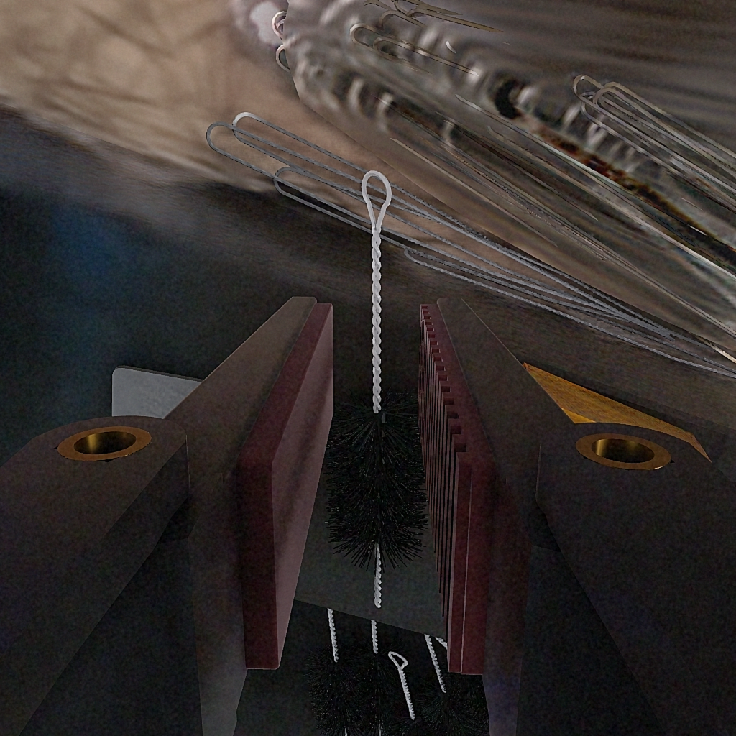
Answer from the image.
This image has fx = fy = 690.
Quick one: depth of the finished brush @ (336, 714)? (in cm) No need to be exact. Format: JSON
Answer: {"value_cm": 28}
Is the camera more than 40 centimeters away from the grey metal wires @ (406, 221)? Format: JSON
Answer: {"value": false}
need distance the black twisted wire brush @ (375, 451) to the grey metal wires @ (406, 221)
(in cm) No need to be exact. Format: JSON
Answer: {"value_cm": 7}
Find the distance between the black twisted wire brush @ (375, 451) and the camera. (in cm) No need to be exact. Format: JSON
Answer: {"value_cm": 16}
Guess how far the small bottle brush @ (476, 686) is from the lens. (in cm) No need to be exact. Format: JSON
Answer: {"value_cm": 27}
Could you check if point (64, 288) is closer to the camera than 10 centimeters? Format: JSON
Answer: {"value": false}
